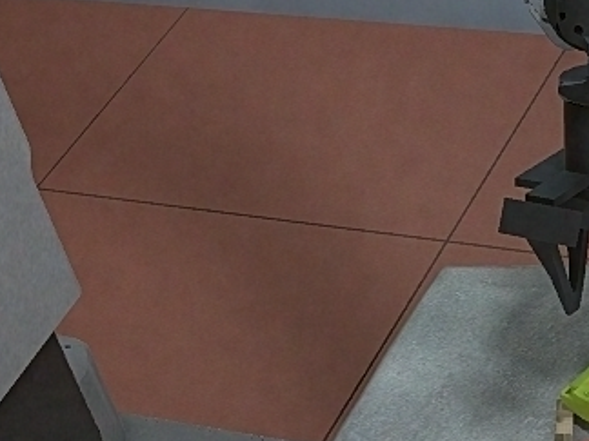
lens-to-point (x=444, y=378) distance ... 1.44 m
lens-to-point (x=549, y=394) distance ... 1.40 m
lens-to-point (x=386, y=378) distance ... 1.46 m
